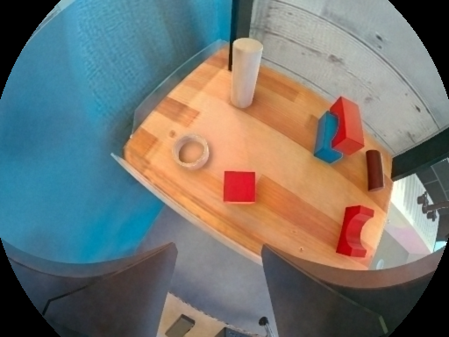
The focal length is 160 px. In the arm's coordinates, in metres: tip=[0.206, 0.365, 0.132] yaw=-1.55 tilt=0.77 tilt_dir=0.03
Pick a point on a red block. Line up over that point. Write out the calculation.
Red block: pixel (345, 139)
Where the gripper would land: (220, 239)
Gap right in the picture ≈ 0.125 m
Gap up in the picture ≈ 0.087 m
Picture right, in the arm's axes = (cos(yaw), sin(yaw)) = (cos(-1.55), sin(-1.55)) = (0.021, -1.000)
Picture up, in the arm's axes = (-sin(yaw), cos(yaw)) = (1.000, 0.021)
Move = gap right × picture right + gap up × picture up = 0.125 × (0.021, -1.000) + 0.087 × (1.000, 0.021) = (0.090, -0.123) m
Target = tip + move = (0.206, 0.365) + (0.090, -0.123) = (0.296, 0.242) m
Distance to move = √(0.090² + (-0.123)²) = 0.152 m
Already lined up (within 0.02 m)? 0.152 ≥ 0.02, so no
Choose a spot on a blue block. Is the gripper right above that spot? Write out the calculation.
Blue block: pixel (329, 128)
Where the gripper would land: (220, 239)
Gap right in the picture ≈ 0.129 m
Gap up in the picture ≈ 0.115 m
Picture right, in the arm's axes = (cos(yaw), sin(yaw)) = (cos(-1.55), sin(-1.55)) = (0.021, -1.000)
Picture up, in the arm's axes = (-sin(yaw), cos(yaw)) = (1.000, 0.021)
Move = gap right × picture right + gap up × picture up = 0.129 × (0.021, -1.000) + 0.115 × (1.000, 0.021) = (0.118, -0.127) m
Target = tip + move = (0.206, 0.365) + (0.118, -0.127) = (0.324, 0.238) m
Distance to move = √(0.118² + (-0.127)²) = 0.173 m
Lined up (within 0.02 m)? 0.173 ≥ 0.02, so no
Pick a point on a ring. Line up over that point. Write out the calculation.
Ring: pixel (180, 142)
Where the gripper would land: (220, 239)
Gap right in the picture ≈ -0.048 m
Gap up in the picture ≈ 0.102 m
Picture right, in the arm's axes = (cos(yaw), sin(yaw)) = (cos(-1.55), sin(-1.55)) = (0.021, -1.000)
Picture up, in the arm's axes = (-sin(yaw), cos(yaw)) = (1.000, 0.021)
Move = gap right × picture right + gap up × picture up = -0.048 × (0.021, -1.000) + 0.102 × (1.000, 0.021) = (0.101, 0.050) m
Target = tip + move = (0.206, 0.365) + (0.101, 0.050) = (0.307, 0.415) m
Distance to move = √(0.101² + 0.050²) = 0.113 m
Already lined up (within 0.02 m)? 0.113 ≥ 0.02, so no
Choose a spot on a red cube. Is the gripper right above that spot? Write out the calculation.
Red cube: pixel (241, 192)
Where the gripper would land: (220, 239)
Gap right in the picture ≈ 0.018 m
Gap up in the picture ≈ 0.043 m
Picture right, in the arm's axes = (cos(yaw), sin(yaw)) = (cos(-1.55), sin(-1.55)) = (0.021, -1.000)
Picture up, in the arm's axes = (-sin(yaw), cos(yaw)) = (1.000, 0.021)
Move = gap right × picture right + gap up × picture up = 0.018 × (0.021, -1.000) + 0.043 × (1.000, 0.021) = (0.043, -0.017) m
Target = tip + move = (0.206, 0.365) + (0.043, -0.017) = (0.249, 0.348) m
Distance to move = √(0.043² + (-0.017)²) = 0.046 m
Lined up (within 0.02 m)? 0.046 ≥ 0.02, so no
